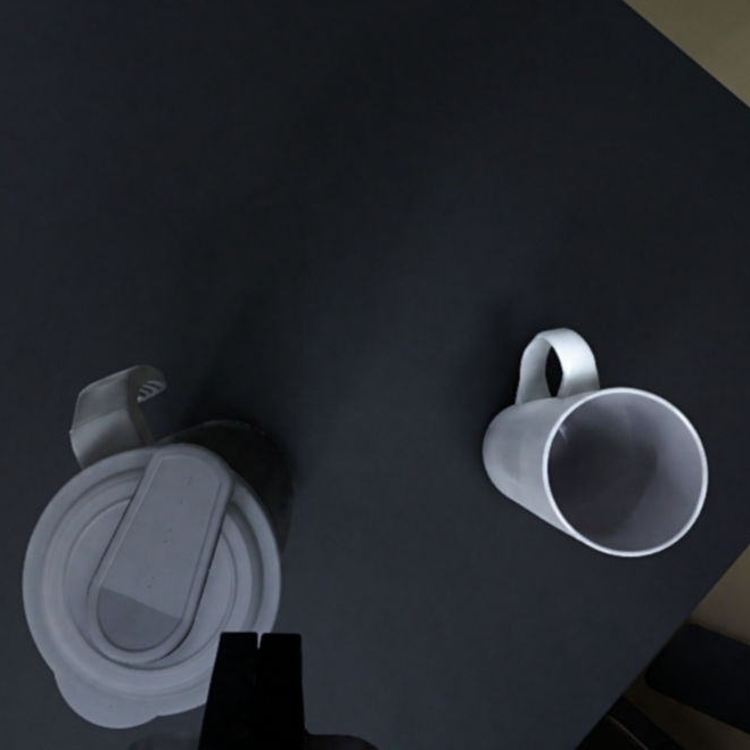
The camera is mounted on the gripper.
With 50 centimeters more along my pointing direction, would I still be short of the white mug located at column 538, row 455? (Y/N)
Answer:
N.
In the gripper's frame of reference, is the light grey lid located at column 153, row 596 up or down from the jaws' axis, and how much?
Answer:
Down 2.0 centimeters.
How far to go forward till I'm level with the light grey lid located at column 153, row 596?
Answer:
About 8.3 centimeters.
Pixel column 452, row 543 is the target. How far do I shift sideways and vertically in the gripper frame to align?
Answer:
Right 11.8 centimeters, then down 8.6 centimeters.
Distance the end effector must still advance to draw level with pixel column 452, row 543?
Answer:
About 31.4 centimeters.
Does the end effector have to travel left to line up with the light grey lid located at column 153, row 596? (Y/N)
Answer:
Y.
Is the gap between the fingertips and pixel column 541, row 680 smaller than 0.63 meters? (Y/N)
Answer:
Y.
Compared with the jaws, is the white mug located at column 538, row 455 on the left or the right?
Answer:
Right.
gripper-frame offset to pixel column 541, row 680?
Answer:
Right 17.6 centimeters, then down 17.5 centimeters, then forward 30.0 centimeters.
